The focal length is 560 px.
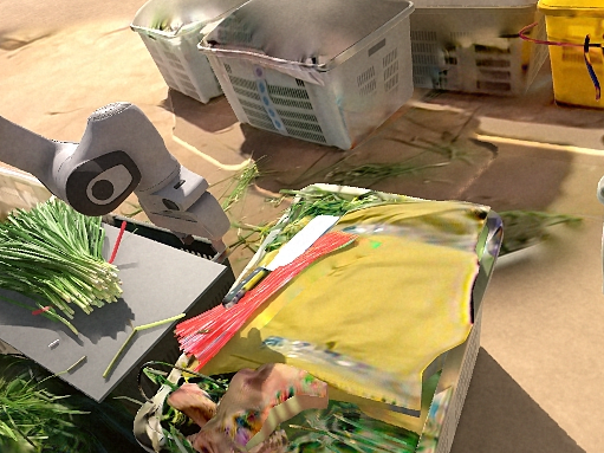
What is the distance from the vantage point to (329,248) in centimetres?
104.6

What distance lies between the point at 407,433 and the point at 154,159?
55.1cm

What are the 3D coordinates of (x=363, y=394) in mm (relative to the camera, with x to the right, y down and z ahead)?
(88, 241, 815)

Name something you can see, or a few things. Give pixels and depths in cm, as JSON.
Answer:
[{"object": "yellow sack", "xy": [421, 289], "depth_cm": 93.2}]

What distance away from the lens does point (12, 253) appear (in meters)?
1.291

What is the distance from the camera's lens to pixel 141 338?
111.6 cm

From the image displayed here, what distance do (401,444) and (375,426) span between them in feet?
0.137

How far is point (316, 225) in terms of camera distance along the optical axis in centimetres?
116.0

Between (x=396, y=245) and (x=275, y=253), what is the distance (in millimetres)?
250

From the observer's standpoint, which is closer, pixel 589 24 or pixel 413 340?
pixel 413 340

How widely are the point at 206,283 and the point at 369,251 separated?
1.251 feet

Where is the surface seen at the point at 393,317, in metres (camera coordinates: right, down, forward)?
(0.144, 0.144, 0.898)

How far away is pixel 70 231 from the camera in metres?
1.372

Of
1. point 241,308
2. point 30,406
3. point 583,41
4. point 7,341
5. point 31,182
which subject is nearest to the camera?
point 241,308

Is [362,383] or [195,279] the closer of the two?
[362,383]

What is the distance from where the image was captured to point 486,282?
3.164 feet

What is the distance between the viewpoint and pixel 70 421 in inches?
42.28

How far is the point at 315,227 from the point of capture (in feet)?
3.785
